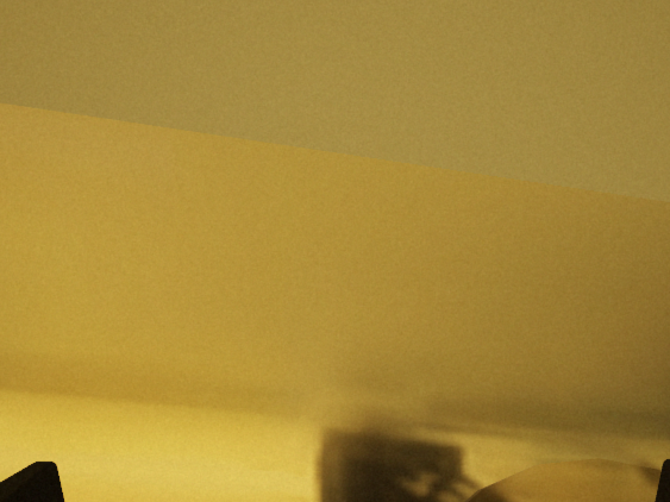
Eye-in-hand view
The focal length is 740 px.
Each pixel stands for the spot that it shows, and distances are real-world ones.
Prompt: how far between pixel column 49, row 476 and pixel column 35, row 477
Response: Estimated: 0.005 metres.

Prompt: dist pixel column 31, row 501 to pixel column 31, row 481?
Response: My estimate is 0.003 metres.

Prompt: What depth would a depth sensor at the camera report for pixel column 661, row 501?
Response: Pixel column 661, row 501 sits about 0.109 metres away.

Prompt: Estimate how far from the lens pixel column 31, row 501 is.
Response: The depth is 0.101 metres.

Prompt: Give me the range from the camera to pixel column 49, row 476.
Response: Its depth is about 0.107 metres.

